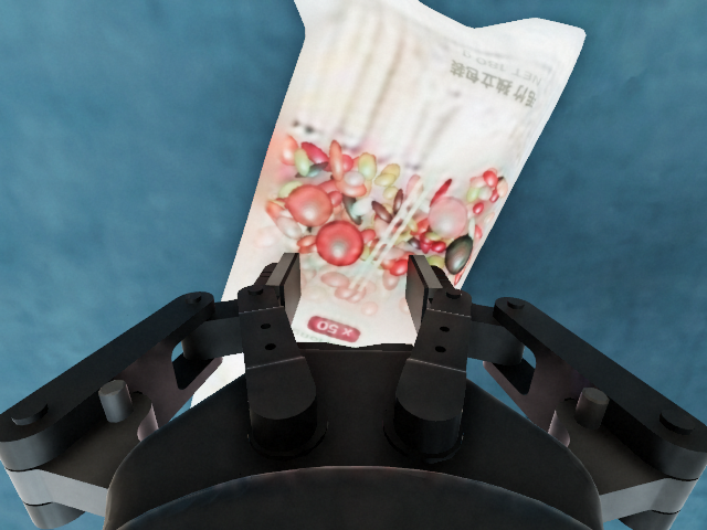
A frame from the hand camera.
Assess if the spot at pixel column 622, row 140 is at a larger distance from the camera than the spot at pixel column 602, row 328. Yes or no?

No

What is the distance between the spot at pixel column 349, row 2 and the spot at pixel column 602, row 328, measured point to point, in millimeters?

207

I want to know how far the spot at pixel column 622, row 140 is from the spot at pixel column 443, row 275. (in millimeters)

109

